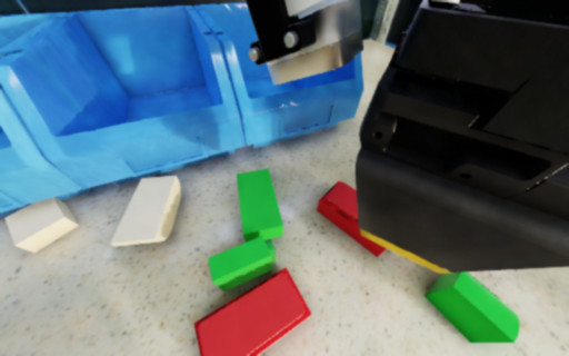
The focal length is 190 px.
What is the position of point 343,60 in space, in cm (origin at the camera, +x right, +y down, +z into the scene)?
(2.6, -5.1, 8.3)

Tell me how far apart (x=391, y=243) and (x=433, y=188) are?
3.2cm

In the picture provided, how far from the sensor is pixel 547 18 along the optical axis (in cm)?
4.2

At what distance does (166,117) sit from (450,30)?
7.44 inches

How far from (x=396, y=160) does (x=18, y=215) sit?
0.28 meters

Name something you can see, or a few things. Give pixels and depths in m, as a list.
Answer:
- long green toy brick (265, 225): 0.151 m
- small white toy brick (50, 221): 0.160 m
- block (156, 209): 0.159 m
- small green toy brick (238, 260): 0.126 m
- blue container (85, 92): 0.203 m
- red toy brick (245, 325): 0.110 m

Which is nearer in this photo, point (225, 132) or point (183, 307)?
point (183, 307)

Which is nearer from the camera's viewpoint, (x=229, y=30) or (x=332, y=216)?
(x=332, y=216)

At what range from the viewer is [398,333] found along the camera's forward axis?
0.418 ft

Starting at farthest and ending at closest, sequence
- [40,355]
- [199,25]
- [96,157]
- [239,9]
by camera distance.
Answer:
[239,9]
[199,25]
[96,157]
[40,355]

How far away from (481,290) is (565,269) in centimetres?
11.0

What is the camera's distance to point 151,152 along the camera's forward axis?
17.7cm

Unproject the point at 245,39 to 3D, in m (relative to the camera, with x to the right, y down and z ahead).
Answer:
(-0.069, -0.241, 0.333)

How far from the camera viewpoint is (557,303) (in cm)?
14.0

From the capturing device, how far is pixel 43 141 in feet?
0.47

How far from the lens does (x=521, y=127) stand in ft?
0.13

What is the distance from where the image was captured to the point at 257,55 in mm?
78

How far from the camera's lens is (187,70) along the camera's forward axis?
330mm
